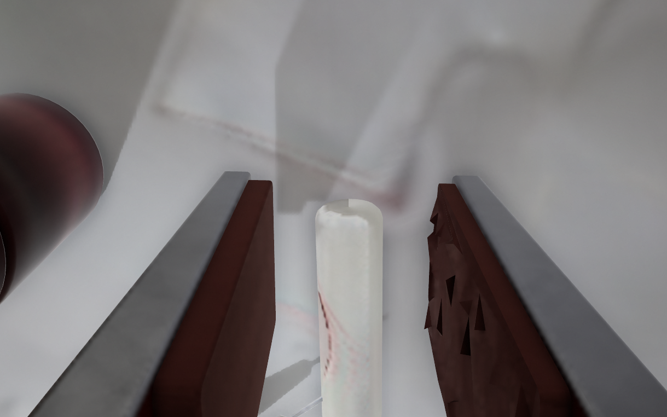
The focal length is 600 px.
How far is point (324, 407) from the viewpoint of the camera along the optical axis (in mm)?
96

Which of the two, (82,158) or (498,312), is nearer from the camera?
(498,312)

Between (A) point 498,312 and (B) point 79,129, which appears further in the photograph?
(B) point 79,129

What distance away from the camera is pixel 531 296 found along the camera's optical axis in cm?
4.7

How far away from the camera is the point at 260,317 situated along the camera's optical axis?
0.219 ft

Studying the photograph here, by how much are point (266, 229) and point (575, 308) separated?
0.122ft

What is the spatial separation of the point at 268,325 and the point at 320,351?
0.02 m

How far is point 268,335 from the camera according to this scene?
76mm

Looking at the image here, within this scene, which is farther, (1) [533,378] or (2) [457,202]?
(2) [457,202]

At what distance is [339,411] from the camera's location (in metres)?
0.09

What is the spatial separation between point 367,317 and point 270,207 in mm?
24

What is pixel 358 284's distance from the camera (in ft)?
0.28

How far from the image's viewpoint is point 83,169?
0.08 m

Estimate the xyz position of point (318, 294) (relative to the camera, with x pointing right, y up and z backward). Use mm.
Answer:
(-2, -13, -89)

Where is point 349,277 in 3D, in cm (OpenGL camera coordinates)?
(0.2, -1.0, -8.4)

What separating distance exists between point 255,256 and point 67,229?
0.103 feet

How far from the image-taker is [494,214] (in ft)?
0.21
